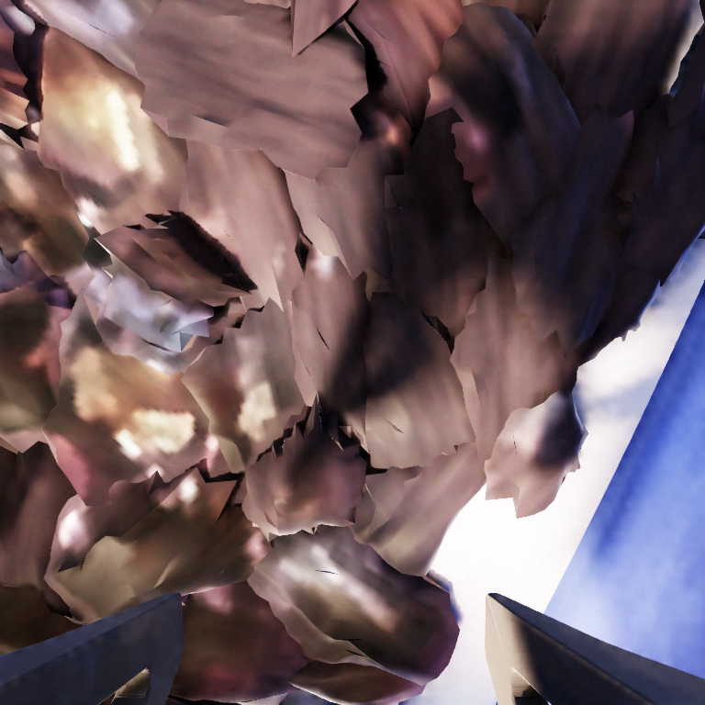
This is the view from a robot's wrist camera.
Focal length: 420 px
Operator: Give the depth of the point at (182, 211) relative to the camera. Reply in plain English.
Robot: The point at (182, 211) sits about 13.5 centimetres away.
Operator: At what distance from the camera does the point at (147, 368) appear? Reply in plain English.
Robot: The depth is 14.2 centimetres.
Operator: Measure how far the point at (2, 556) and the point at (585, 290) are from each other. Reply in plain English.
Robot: 20.3 centimetres or so.
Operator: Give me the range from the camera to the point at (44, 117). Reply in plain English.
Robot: The camera is 13.3 centimetres from the point at (44, 117).
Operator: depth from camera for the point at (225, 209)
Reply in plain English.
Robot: Depth: 13.5 centimetres.
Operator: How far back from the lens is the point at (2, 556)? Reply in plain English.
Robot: 13.7 centimetres from the camera.
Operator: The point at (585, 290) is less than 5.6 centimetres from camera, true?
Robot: No.
